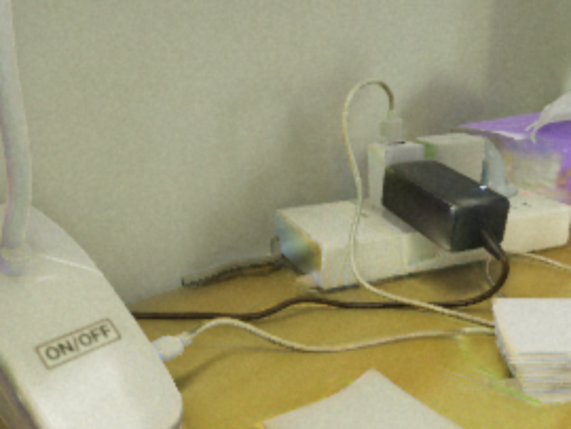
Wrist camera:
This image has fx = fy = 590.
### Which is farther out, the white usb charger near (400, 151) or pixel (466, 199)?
white usb charger near (400, 151)

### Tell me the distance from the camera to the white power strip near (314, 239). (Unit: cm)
32.4

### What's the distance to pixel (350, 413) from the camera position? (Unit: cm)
21.2

